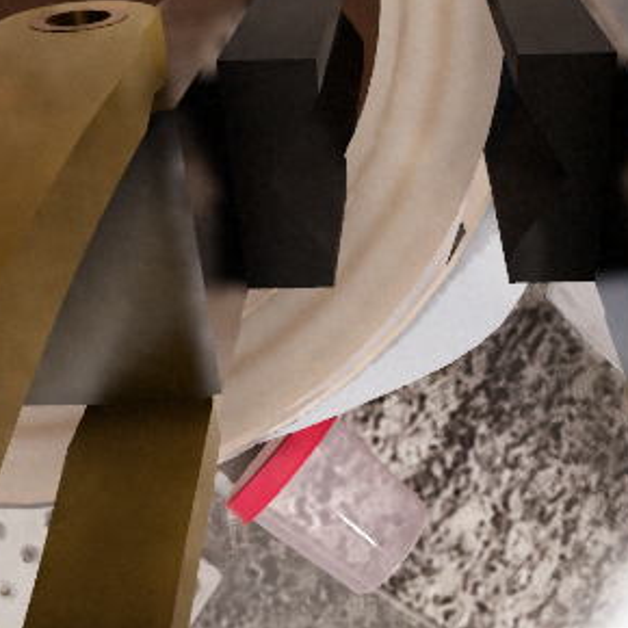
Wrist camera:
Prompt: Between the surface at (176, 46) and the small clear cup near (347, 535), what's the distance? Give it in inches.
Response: 10.3 in

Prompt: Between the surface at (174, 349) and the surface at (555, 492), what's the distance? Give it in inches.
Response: 12.1 in

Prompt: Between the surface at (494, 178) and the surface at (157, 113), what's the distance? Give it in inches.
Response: 1.7 in

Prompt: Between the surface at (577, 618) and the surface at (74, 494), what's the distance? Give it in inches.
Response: 12.8 in

